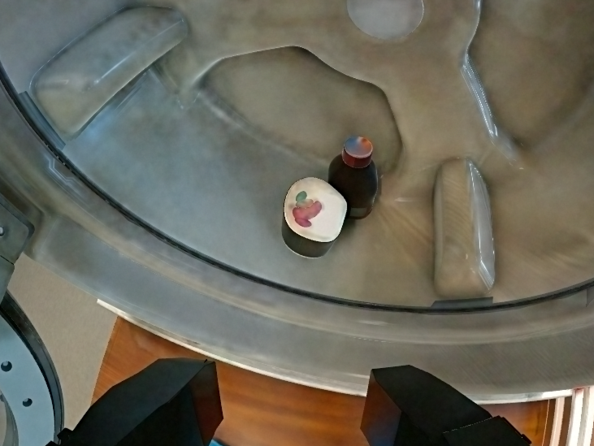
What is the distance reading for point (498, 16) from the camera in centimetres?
7.0

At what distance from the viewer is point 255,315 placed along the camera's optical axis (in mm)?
145

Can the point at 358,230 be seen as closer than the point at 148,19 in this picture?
No

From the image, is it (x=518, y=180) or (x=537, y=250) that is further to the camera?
(x=518, y=180)

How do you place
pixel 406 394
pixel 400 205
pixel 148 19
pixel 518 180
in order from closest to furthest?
pixel 406 394
pixel 148 19
pixel 518 180
pixel 400 205

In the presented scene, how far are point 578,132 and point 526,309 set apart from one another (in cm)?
9.1

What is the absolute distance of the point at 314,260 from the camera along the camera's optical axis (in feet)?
0.492

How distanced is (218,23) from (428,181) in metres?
0.137

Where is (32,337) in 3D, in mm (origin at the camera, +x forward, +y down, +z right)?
(88, 59, -136)

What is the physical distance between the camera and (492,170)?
0.123m

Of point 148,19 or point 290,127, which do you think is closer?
point 148,19

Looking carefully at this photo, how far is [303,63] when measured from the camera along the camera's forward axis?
0.399 feet

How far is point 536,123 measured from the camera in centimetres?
10.2

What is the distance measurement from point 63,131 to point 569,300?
0.215 metres

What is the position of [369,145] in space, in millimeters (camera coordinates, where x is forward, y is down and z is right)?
(126, -37, 34)

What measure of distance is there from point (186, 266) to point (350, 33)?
12.6 cm

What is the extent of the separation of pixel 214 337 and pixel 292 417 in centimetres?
11.8

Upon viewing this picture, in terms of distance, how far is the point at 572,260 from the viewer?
75mm

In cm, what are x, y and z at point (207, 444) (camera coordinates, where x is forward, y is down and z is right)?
(5.6, 6.1, -2.5)

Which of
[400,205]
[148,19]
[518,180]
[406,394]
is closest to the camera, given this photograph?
[406,394]

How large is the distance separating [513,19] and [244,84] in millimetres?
139

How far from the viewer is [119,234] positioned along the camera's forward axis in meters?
0.108

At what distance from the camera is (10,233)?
7.1 cm
